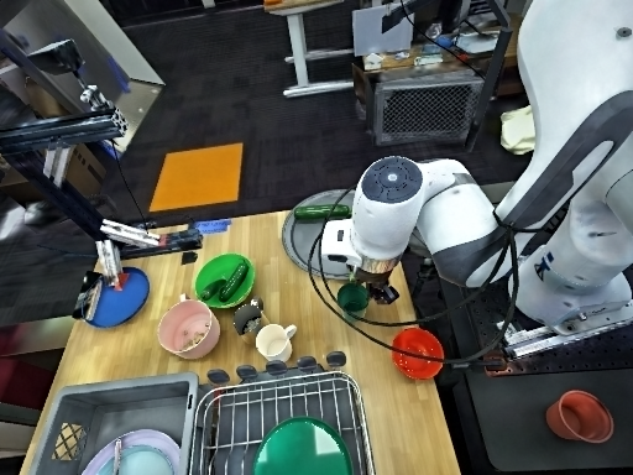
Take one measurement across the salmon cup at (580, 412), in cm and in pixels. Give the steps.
Real size: about 8.4 cm
Endpoints: (577, 440), (584, 392)
Apparent size = sqrt((584 - 577)^2 + (440 - 392)^2) = 49 px
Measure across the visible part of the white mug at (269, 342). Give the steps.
Real size: about 8.2 cm
Endpoints: (255, 341), (290, 344)
Apparent size = sqrt((290 - 255)^2 + (344 - 341)^2) = 35 px
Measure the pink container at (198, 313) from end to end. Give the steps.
Real size: about 14.2 cm
Endpoints: (167, 311), (212, 348)
Apparent size = sqrt((212 - 167)^2 + (348 - 311)^2) = 58 px
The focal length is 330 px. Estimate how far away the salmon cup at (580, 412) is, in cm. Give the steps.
Distance = focal length * real size / apparent size = 330 * 8.4 / 49 = 56.6 cm
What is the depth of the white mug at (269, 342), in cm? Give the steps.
Distance = focal length * real size / apparent size = 330 * 8.2 / 35 = 77.3 cm
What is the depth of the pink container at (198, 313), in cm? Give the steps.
Distance = focal length * real size / apparent size = 330 * 14.2 / 58 = 80.8 cm
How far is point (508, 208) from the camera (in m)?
0.34
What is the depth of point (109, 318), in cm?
88.8
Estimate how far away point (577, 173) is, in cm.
29.7
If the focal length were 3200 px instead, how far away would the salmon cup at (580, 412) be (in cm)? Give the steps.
Distance = focal length * real size / apparent size = 3200 * 8.4 / 49 = 548.6 cm
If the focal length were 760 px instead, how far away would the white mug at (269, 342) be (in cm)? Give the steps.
Distance = focal length * real size / apparent size = 760 * 8.2 / 35 = 178.1 cm
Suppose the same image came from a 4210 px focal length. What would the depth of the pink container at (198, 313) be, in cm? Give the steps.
Distance = focal length * real size / apparent size = 4210 * 14.2 / 58 = 1030.7 cm
